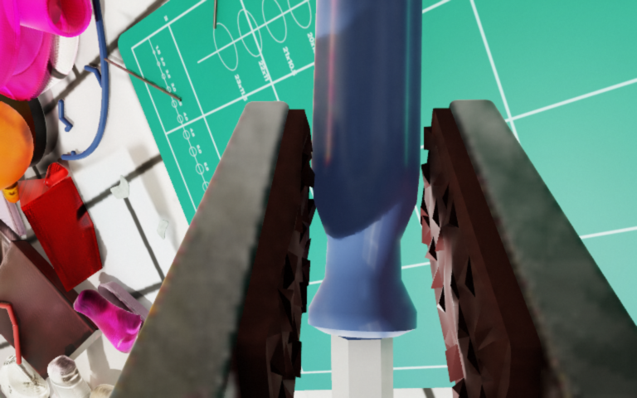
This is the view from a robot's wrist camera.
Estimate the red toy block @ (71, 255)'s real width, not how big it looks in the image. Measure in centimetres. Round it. 4 cm
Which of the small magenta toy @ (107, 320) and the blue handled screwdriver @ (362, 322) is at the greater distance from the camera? the small magenta toy
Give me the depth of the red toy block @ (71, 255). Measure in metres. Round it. 0.37 m
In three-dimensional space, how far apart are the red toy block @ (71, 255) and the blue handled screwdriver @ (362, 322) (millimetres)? 345 mm
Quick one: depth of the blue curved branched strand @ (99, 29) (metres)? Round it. 0.32 m
